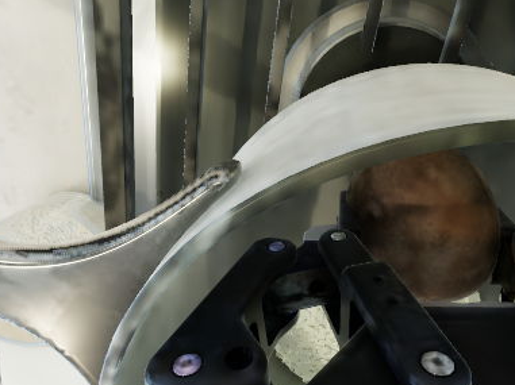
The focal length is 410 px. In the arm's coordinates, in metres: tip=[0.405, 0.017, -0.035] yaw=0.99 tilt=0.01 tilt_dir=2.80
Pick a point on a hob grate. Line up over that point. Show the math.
Hob grate: at (111, 27)
Going straight down, the gripper lands at: (401, 189)
Offset right in the picture ≈ -0.122 m
Offset up in the picture ≈ 0.072 m
Picture right, in the arm's axes = (cos(yaw), sin(yaw)) = (cos(0.99), sin(0.99)) = (0.549, 0.836)
Picture up, in the arm's axes = (-sin(yaw), cos(yaw)) = (-0.836, 0.549)
Move = offset right × picture right + offset up × picture up = -0.122 × (0.549, 0.836) + 0.072 × (-0.836, 0.549) = (-0.127, -0.062) m
New position = tip + move = (0.405, 0.017) + (-0.127, -0.062) = (0.278, -0.045) m
Length of the move = √((-0.127)² + (-0.062)²) = 0.141 m
Lined up already (within 0.02 m)? 0.141 ≥ 0.02, so no
